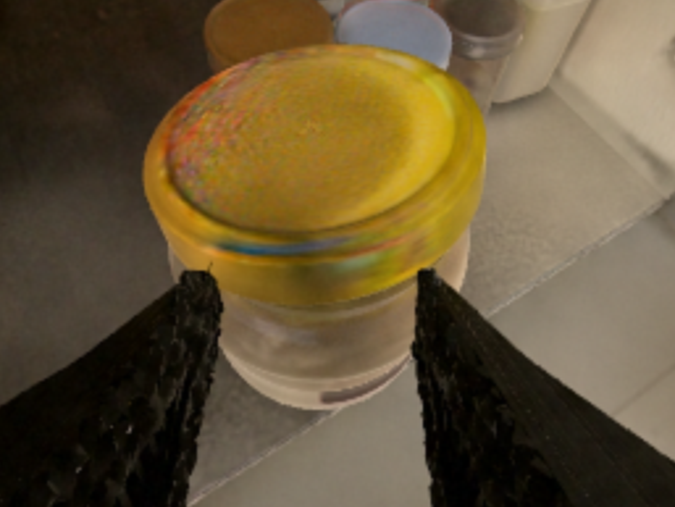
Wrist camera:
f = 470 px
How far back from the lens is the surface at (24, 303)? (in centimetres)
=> 31.5 centimetres
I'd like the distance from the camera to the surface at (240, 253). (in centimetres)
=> 12.9 centimetres
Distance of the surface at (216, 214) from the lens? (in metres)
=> 0.138 metres
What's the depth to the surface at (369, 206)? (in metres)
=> 0.133 metres
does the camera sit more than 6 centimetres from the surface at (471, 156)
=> yes
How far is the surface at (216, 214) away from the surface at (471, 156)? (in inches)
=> 3.1 inches
